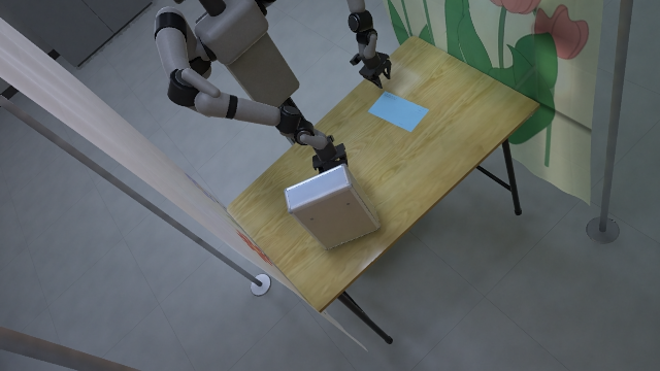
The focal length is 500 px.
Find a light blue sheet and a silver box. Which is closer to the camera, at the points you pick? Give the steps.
Light blue sheet: pixel (400, 115), depth ≈ 176.3 cm
Silver box: pixel (322, 216), depth ≈ 143.9 cm
Depths: 143.9 < 176.3
Closer to the camera: silver box
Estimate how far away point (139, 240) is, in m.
3.018
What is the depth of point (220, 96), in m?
1.302
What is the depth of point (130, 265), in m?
2.944
